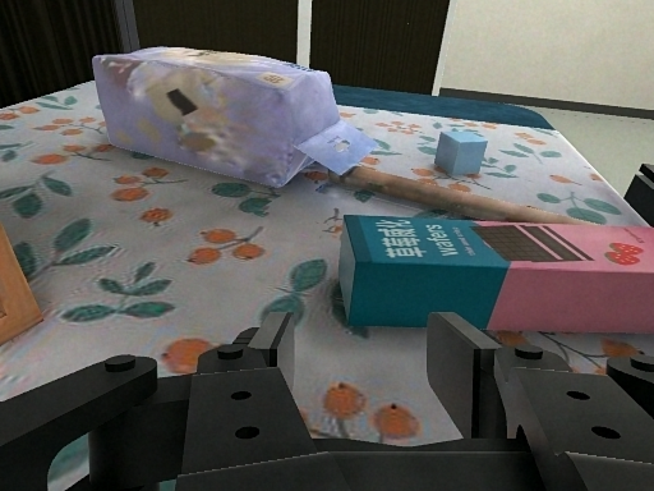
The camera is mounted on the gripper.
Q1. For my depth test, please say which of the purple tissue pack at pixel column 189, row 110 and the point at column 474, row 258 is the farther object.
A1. The purple tissue pack at pixel column 189, row 110.

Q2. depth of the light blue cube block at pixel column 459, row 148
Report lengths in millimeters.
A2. 417 mm.

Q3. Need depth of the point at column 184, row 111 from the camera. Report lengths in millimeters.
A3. 374 mm.

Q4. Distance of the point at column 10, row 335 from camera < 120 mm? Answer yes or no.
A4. No.

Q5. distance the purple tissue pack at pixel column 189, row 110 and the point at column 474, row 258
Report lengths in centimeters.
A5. 28.3 cm.

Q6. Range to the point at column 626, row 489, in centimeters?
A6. 2.9 cm.

